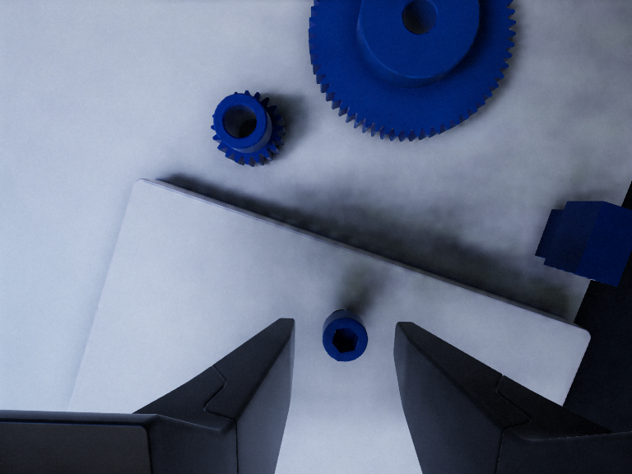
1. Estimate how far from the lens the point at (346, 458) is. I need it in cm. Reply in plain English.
The distance between the lens and the point at (346, 458) is 12.8cm.
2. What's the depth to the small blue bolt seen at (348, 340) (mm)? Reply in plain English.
In camera coordinates, the small blue bolt seen at (348, 340) has a depth of 114mm.
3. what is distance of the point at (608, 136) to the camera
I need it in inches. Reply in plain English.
From the viewpoint of this photo, the point at (608, 136) is 5.2in away.
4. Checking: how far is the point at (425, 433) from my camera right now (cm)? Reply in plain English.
Measured from the camera, the point at (425, 433) is 8.0cm away.
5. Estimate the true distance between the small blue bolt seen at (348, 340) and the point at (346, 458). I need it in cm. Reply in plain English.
From the small blue bolt seen at (348, 340) to the point at (346, 458) it is 4.4cm.
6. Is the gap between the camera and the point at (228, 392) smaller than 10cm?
Yes
